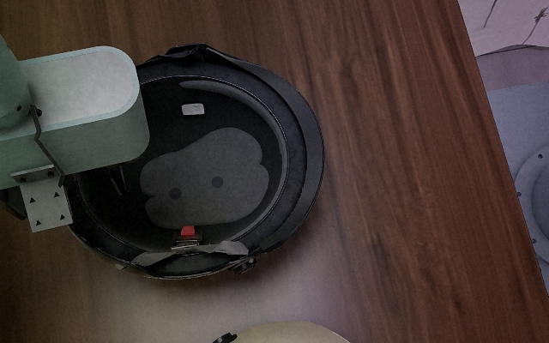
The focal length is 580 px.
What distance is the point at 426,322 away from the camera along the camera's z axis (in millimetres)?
621

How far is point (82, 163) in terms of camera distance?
0.397m

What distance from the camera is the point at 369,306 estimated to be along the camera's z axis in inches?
24.56

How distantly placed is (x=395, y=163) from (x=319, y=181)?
0.531ft

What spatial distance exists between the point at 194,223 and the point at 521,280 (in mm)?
362

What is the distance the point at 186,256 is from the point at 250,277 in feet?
0.437

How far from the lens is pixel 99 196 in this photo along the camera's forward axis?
57.5cm

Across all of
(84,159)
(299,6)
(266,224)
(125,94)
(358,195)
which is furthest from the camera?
(299,6)

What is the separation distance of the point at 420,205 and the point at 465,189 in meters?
0.056

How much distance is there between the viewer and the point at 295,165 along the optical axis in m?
0.551

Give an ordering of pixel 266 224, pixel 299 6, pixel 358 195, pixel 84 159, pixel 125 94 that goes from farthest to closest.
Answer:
pixel 299 6, pixel 358 195, pixel 266 224, pixel 84 159, pixel 125 94

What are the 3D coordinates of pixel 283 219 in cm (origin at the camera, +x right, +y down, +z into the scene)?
(0.8, 4.4, 53.3)

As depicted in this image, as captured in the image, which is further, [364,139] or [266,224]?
[364,139]

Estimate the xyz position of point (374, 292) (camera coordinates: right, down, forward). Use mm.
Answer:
(108, 132, 628)

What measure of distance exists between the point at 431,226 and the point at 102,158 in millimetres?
394

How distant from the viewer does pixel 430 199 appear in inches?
25.91

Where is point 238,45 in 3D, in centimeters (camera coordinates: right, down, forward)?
(-4.4, -15.3, 70.5)

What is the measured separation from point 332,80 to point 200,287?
287 mm

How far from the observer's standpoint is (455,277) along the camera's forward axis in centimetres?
63.5

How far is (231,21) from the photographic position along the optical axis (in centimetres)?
71.3

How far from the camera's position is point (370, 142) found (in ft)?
2.215

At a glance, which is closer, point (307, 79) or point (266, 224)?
point (266, 224)

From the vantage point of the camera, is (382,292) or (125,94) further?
(382,292)
